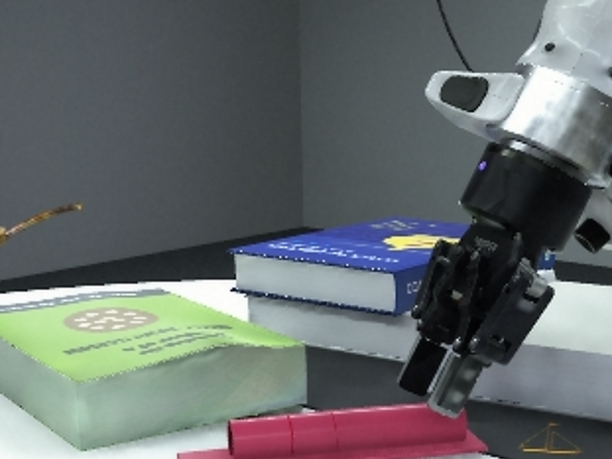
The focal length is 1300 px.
(1) distance from the black mat @ x=593, y=446 to the green book @ x=178, y=353 in meters? Answer in JSON.
Solution: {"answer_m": 0.282}
(2) Please compare the blue book @ x=374, y=249 and the green book @ x=178, y=353 and say which is nearer to the camera. Answer in JSON.
Solution: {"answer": "green book"}
(3) Which one is farther, camera-wise: the spot at x=607, y=125 or the spot at x=237, y=296? Answer in JSON.
Solution: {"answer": "spot at x=237, y=296"}
(4) Could you estimate how far the black mat @ x=593, y=446 is from the camera in meters? Answer in JSON.
Solution: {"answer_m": 0.839}
